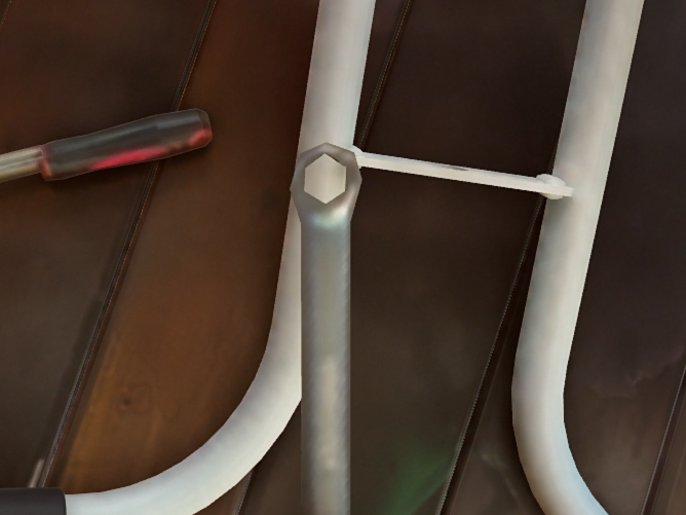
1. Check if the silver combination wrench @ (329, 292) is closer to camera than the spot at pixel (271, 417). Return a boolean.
True
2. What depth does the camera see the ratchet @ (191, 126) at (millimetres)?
387
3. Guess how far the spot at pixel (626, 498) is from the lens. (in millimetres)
413
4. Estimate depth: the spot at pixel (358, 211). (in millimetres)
411
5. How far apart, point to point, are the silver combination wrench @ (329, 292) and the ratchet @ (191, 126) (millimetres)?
181
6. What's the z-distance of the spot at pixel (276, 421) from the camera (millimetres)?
378
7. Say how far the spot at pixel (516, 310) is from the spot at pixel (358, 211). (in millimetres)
77
